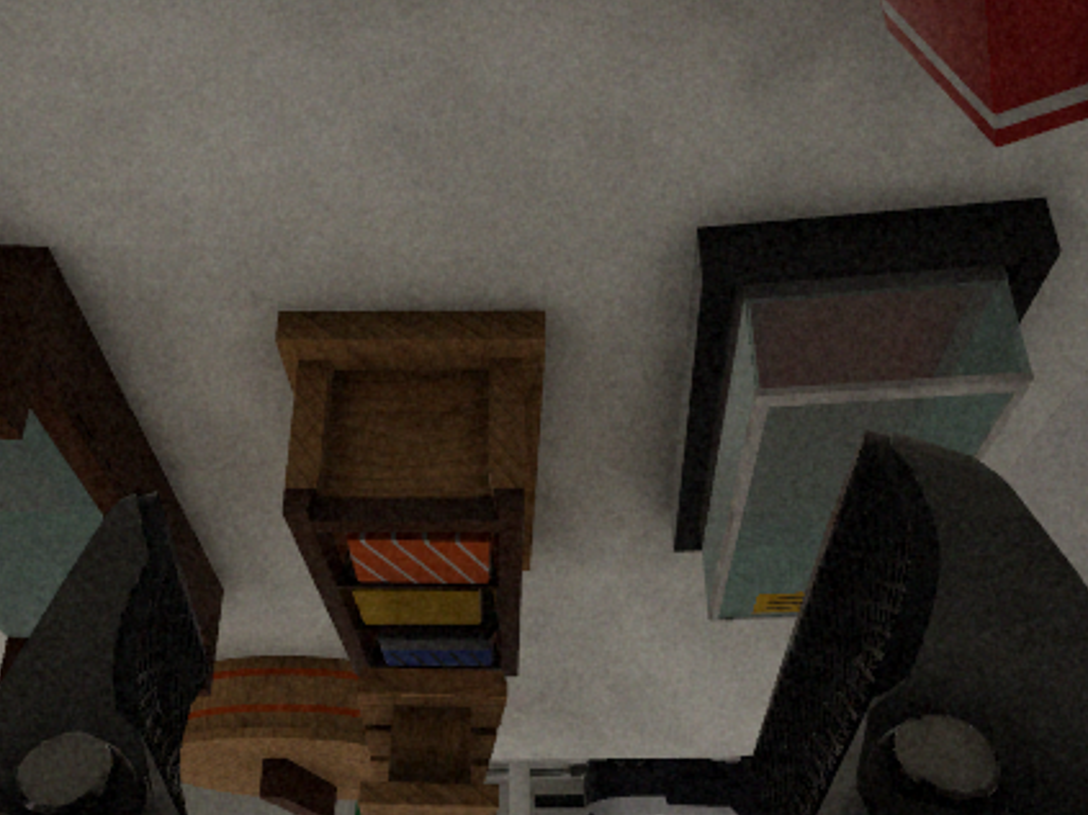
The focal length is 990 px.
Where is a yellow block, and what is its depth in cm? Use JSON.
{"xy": [415, 608], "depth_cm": 31.2}
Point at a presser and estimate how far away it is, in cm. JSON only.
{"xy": [423, 736], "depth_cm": 26.9}
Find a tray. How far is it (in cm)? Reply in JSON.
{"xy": [1032, 253], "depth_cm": 21.9}
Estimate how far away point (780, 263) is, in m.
0.228
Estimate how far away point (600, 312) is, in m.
0.266
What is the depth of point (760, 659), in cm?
53.1
